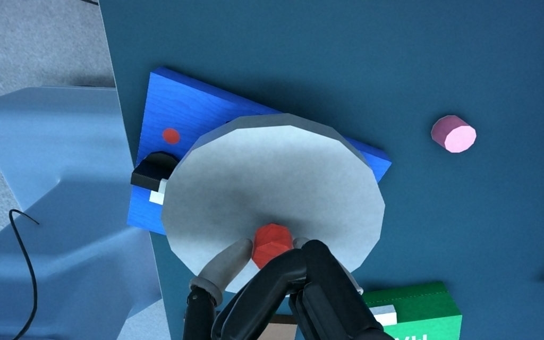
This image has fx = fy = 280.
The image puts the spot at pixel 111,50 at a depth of 22 cm.
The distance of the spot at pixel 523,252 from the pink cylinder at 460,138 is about 21 cm.
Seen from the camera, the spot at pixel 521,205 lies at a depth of 29 cm.
